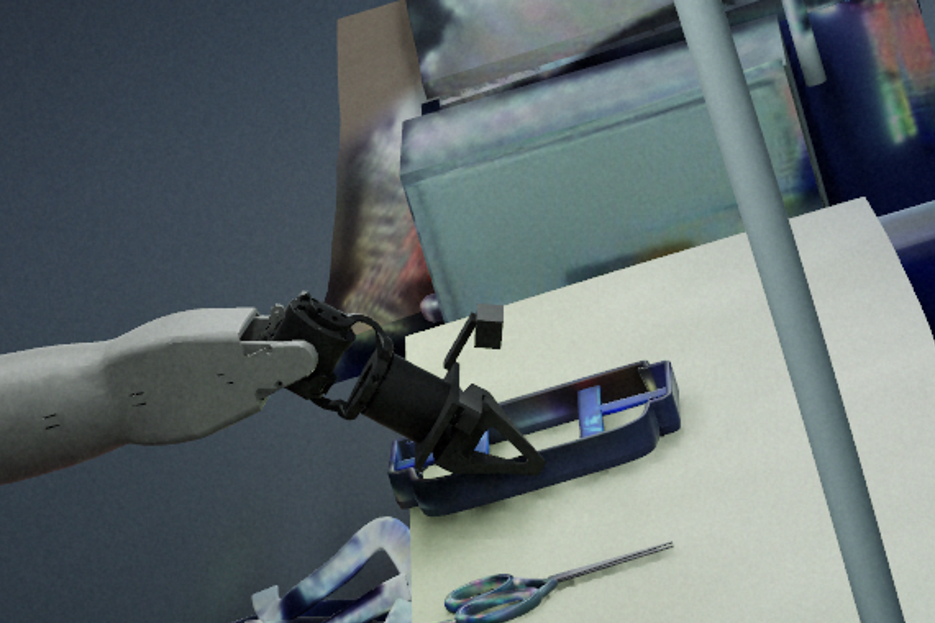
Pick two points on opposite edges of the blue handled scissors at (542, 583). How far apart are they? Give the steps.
Physical span ≈ 18.2 cm
Endpoints: (453, 613), (671, 541)
Span in the image = √((671 − 453)² + (613 − 541)²) = 230 px
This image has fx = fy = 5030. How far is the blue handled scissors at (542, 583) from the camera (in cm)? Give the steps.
Depth = focal length × physical span ÷ span in the image = 5030 × 18.2 ÷ 230 = 398.0 cm
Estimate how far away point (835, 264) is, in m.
4.48
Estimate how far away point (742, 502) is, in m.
4.02
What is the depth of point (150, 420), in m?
4.12
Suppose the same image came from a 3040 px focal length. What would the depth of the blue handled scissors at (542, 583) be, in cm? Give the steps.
Depth = focal length × physical span ÷ span in the image = 3040 × 18.2 ÷ 230 = 240.6 cm
